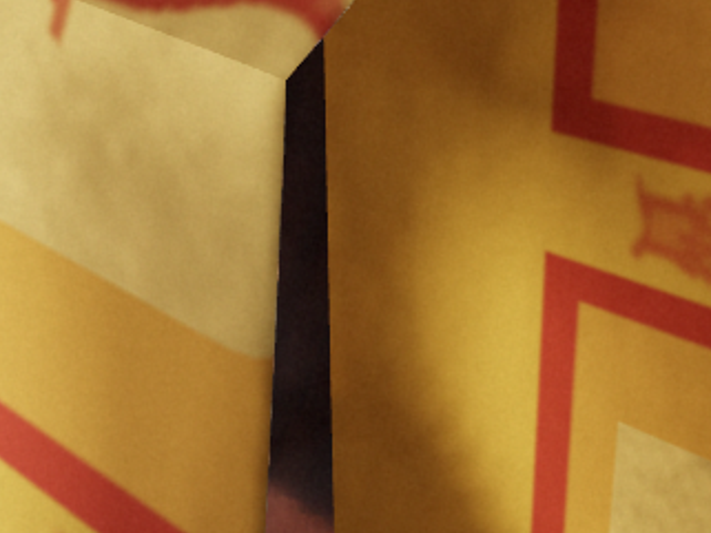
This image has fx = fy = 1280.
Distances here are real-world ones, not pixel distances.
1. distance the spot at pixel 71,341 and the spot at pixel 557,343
12.2 centimetres
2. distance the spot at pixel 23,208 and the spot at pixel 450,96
11.7 centimetres
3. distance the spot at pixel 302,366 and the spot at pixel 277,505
4.3 centimetres
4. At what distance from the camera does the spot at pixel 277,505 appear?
31.0 centimetres
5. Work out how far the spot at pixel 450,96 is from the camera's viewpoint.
20.7 centimetres
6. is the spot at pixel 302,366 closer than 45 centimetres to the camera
yes
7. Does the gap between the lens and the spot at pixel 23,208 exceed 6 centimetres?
yes
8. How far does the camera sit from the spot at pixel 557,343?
21.0 centimetres
